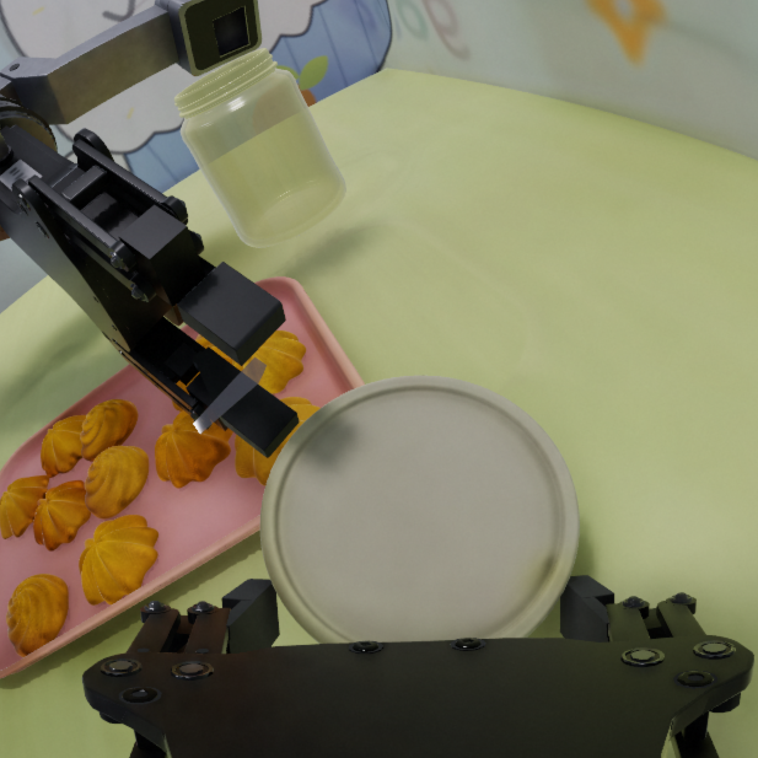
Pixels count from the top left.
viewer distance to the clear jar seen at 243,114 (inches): 12.2
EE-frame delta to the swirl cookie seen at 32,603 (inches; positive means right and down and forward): [-6.6, 1.3, 2.7]
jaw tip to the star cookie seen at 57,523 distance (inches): 8.0
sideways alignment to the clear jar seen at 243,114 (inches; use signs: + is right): -4.1
